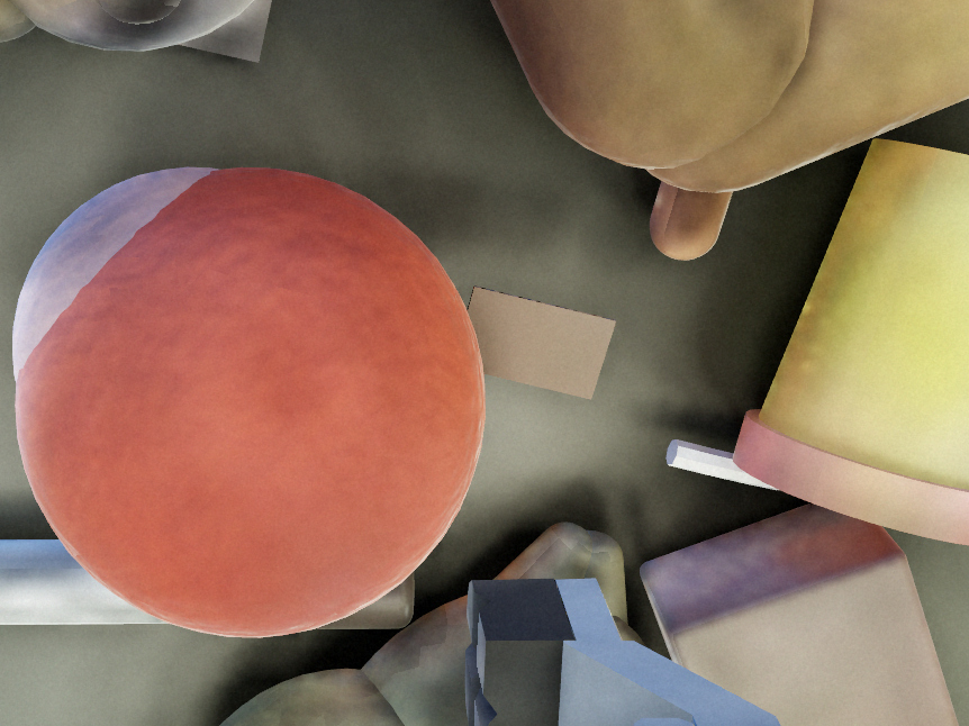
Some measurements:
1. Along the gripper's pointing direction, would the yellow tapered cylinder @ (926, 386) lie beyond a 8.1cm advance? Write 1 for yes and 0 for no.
0
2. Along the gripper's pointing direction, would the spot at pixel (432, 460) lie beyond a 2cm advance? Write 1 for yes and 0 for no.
1
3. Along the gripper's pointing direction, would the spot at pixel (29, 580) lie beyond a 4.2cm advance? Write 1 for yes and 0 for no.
1
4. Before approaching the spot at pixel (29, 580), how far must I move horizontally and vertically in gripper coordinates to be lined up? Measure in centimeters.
left 4, down 4
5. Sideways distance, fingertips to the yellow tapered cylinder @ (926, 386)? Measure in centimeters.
right 11
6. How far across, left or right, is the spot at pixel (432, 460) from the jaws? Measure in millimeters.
right 28
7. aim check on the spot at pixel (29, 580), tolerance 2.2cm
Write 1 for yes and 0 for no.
0
